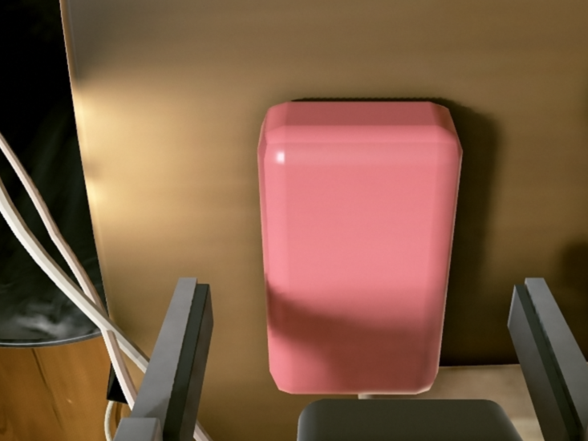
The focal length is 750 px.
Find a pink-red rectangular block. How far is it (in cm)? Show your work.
Location: (368, 317)
Edge pixels: (263, 248), (451, 248)
Size in pixels = 451 - 263 = 188 px
True size: about 4.3 cm
Depth = focal length * true size / size in pixels = 750 * 4.3 / 188 = 17.2 cm
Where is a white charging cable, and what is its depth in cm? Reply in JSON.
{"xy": [97, 314], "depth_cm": 20.7}
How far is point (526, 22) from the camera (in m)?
0.17
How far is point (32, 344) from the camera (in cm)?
45.3
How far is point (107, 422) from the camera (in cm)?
88.7
